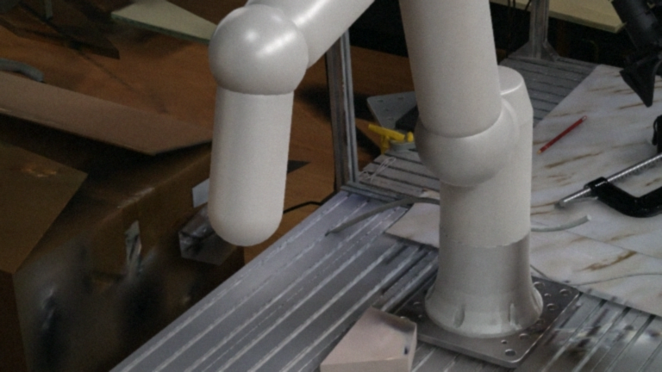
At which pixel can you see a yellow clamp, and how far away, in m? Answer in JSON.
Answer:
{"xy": [387, 133], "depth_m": 2.902}

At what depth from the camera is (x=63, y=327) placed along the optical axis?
9.010 feet

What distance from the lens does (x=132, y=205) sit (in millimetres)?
2822

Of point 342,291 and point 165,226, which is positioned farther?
point 165,226

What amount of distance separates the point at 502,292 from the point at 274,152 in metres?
0.717

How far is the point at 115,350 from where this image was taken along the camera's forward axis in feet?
9.479

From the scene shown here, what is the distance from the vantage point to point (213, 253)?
118.21 inches

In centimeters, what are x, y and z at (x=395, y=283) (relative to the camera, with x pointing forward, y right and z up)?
(236.3, 10.0, -15.3)

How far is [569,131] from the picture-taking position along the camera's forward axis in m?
2.943

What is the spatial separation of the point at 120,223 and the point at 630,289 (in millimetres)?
990

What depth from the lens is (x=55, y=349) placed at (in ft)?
9.000

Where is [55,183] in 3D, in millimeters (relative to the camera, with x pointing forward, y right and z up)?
(2815, -513, 4)

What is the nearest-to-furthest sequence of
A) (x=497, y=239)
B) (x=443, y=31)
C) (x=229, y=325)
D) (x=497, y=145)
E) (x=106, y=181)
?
1. (x=443, y=31)
2. (x=497, y=145)
3. (x=497, y=239)
4. (x=229, y=325)
5. (x=106, y=181)

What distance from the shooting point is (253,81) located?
59.59 inches

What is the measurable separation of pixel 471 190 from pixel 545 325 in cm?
25.2

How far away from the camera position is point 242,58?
1507mm

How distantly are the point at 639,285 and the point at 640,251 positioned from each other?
24.3cm

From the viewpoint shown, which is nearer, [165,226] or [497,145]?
[497,145]
